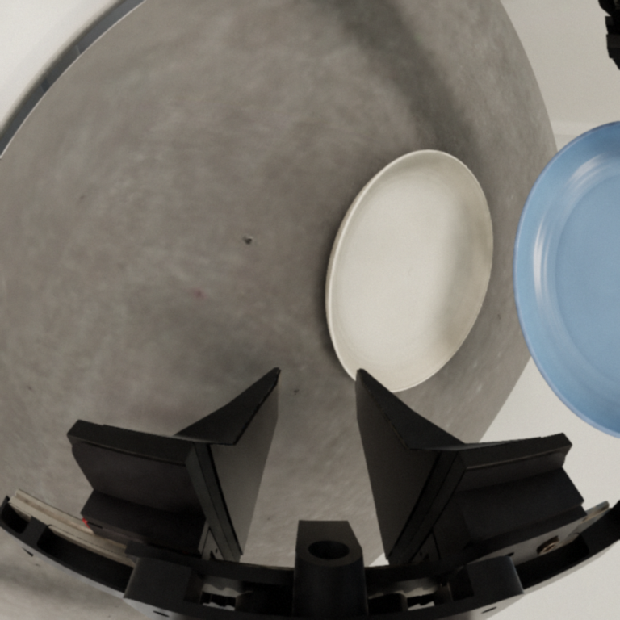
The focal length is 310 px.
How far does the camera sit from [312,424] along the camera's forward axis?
254 millimetres

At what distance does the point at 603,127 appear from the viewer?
0.109 metres

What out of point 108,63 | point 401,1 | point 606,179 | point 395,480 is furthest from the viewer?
point 401,1

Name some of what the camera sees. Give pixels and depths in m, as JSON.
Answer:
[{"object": "white plate", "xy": [416, 274], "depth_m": 0.251}]

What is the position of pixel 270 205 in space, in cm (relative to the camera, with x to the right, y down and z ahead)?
(-2.3, -6.2, 17.5)

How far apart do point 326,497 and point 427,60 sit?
0.453 metres

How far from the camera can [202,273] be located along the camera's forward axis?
0.168 meters

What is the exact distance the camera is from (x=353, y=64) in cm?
16.6

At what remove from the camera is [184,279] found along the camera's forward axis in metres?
0.164

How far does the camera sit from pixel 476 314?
0.283m

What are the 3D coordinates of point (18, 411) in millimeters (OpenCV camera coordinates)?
(-184, 64, 126)

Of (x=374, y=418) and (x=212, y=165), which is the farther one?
(x=212, y=165)

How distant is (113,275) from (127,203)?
0.039 meters

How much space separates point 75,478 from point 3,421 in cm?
6.9

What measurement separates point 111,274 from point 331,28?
21.0cm

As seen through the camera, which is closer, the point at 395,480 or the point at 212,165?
the point at 395,480

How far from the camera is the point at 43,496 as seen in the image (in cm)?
14.4

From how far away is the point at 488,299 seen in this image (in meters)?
0.347
